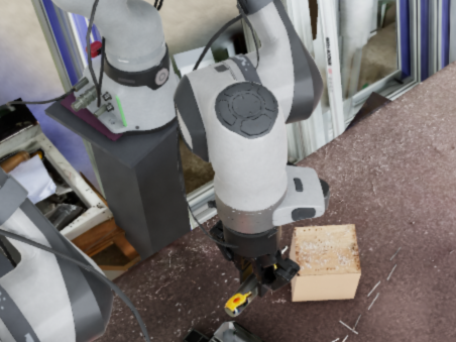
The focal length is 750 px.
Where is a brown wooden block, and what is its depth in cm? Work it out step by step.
Pixel: (332, 253)
Edges: (323, 226), (327, 299)
Size in pixels = √((327 - 323)² + (299 - 226)²) = 73 px
Physical size ≈ 11.8 cm
Distance from the camera = focal length · physical size / size in pixels = 750 · 11.8 / 73 = 121.2 cm
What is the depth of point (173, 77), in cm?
146.4
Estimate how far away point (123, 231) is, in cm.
178.9
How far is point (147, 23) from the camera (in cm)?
130.5
